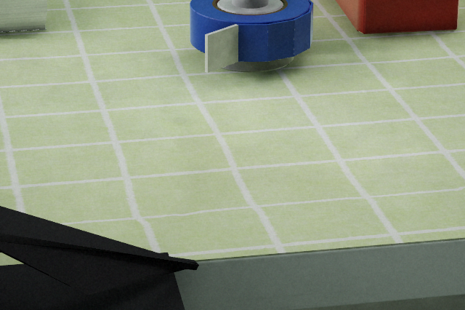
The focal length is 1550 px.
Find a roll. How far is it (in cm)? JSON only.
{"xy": [211, 39], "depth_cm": 75.6}
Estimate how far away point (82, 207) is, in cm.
63.9
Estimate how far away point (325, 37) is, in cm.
84.4
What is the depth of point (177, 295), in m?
0.54
